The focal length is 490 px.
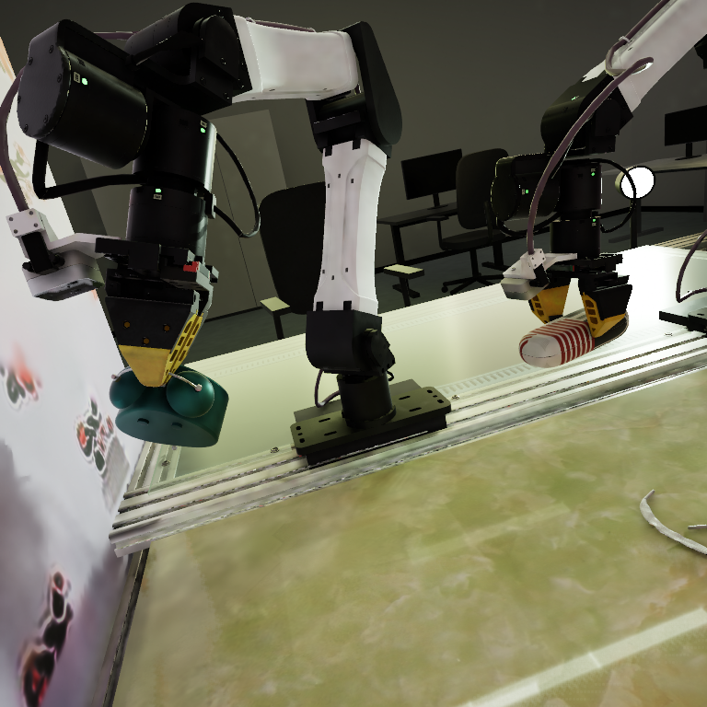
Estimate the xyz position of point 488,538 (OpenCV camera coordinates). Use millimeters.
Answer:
(116, 159, 422)

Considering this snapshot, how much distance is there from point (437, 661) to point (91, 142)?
15.91 inches

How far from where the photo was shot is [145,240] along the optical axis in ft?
1.146

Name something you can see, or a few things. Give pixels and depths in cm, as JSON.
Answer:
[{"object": "lace", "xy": [669, 534], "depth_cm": 38.3}, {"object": "teal alarm clock", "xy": [200, 404], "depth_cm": 39.5}]

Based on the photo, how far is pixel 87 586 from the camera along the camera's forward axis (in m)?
0.464

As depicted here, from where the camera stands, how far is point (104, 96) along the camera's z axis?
0.302 metres

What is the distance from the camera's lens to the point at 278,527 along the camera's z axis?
0.491 metres

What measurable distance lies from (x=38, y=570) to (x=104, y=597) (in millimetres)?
123

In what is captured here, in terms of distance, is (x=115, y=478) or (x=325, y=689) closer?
(x=325, y=689)

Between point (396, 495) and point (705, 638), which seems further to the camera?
point (396, 495)

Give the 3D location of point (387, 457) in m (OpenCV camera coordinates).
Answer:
(0.041, 0.125, 0.593)

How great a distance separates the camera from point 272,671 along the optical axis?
342mm

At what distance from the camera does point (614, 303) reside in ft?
1.886

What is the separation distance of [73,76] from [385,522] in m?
0.417

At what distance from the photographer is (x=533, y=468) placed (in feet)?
1.643

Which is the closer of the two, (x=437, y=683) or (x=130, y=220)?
(x=437, y=683)

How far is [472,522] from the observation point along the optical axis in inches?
17.47

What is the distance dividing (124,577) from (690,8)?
896mm
